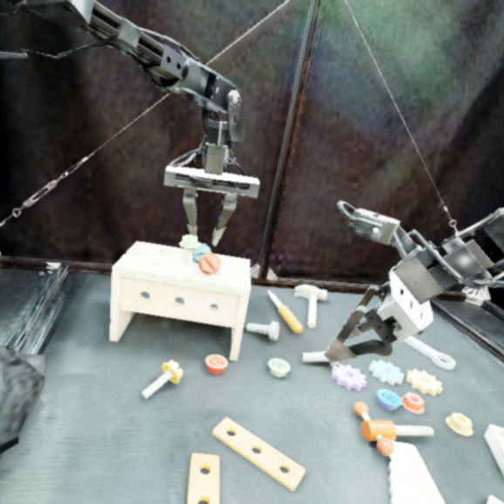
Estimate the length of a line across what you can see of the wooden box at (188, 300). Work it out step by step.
True size ≈ 20.5 cm
Endpoints: (111, 288), (246, 310)
Size in pixels = √((246 - 111)² + (310 - 288)²) = 137 px
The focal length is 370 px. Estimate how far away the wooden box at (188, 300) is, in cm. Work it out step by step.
Depth = focal length × true size / size in pixels = 370 × 20.5 / 137 = 55.4 cm
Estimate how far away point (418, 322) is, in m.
0.348
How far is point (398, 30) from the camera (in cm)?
74.2
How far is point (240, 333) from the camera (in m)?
0.569
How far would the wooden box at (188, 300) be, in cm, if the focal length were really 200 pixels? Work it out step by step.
Depth = focal length × true size / size in pixels = 200 × 20.5 / 137 = 29.9 cm
